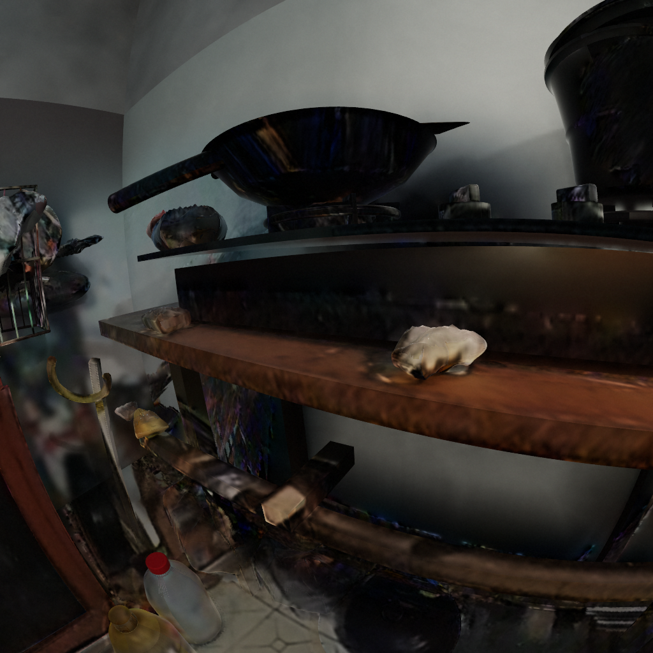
* **the black wok at (333, 168) depth (mm):** 334
* **the small white rag at (458, 347) depth estimate (mm):** 182
* **the spot at (104, 563) depth (from camera) (mm):** 643
* **the spot at (298, 614) distance from viewpoint (mm):** 580
* **the spot at (391, 498) depth value (mm):** 733
* **depth reading for the spot at (18, 388) (mm):** 737
